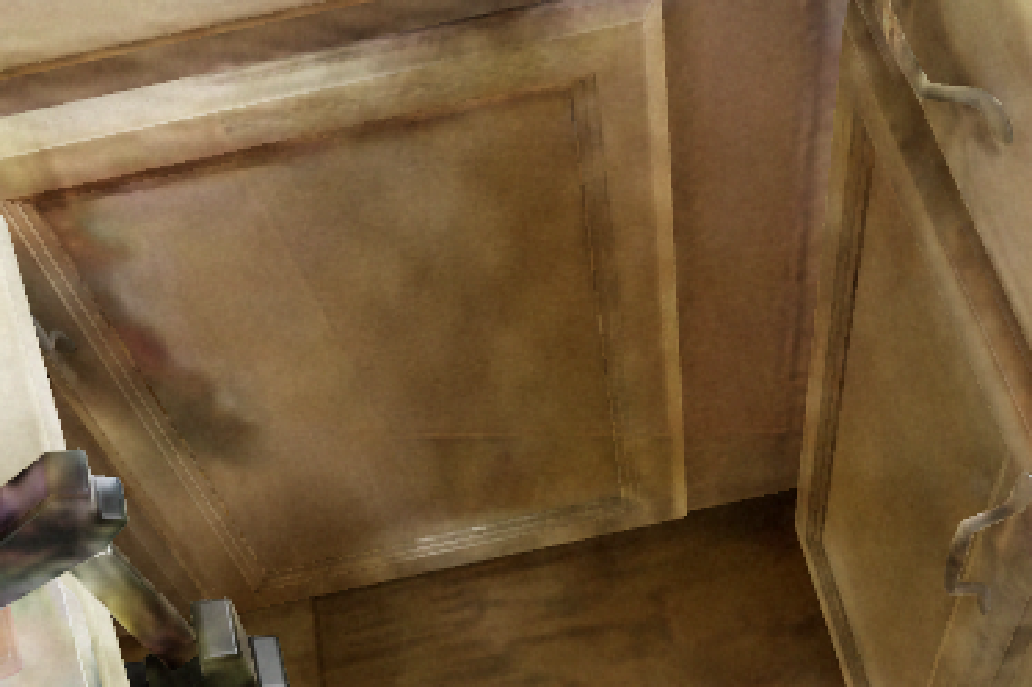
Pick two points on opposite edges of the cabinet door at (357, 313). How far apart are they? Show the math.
Physical size ~ 41.5 cm
Edges: (52, 379), (673, 246)
Apparent size = sqrt((673 - 52)**2 + (379 - 246)**2) = 635 px
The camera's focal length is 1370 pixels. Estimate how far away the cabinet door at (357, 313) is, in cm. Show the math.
Depth = focal length * physical size / apparent size = 1370 * 41.5 / 635 = 89.5 cm
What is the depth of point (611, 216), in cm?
85.9
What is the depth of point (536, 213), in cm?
85.9
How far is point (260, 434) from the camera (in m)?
1.00
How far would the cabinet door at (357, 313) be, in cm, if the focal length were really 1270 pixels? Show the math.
Depth = focal length * physical size / apparent size = 1270 * 41.5 / 635 = 83.0 cm
